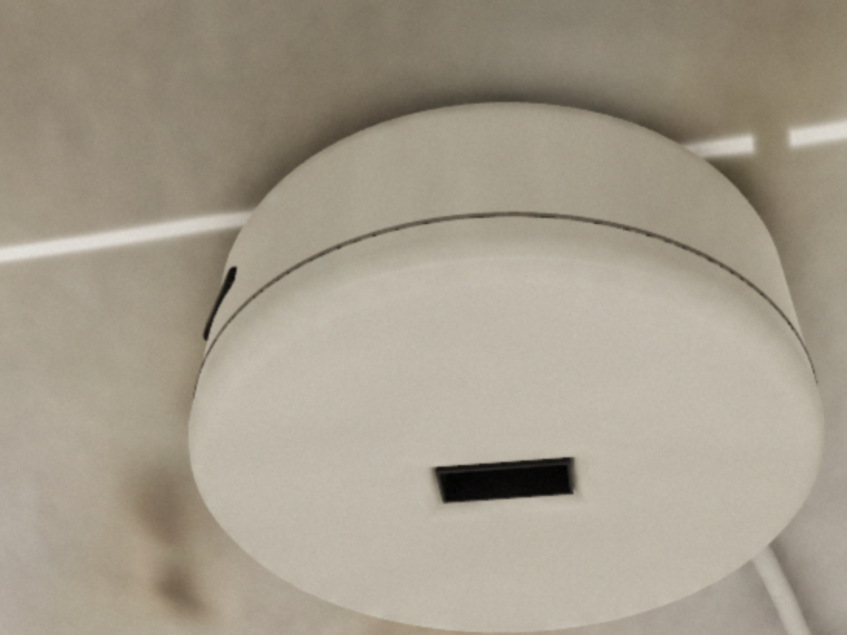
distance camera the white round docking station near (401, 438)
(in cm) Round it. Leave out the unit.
10
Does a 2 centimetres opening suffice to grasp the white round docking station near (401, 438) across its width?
no
